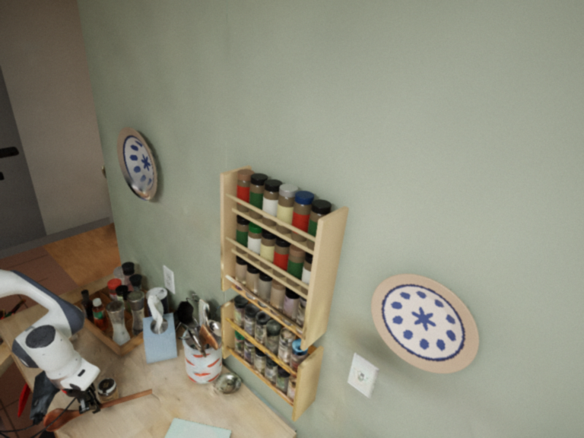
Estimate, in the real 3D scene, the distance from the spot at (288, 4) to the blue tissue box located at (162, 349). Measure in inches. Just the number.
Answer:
48.4
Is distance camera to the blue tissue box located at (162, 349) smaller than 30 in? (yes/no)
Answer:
No.
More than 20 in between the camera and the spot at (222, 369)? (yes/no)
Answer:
Yes.
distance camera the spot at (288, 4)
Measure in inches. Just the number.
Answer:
28.5
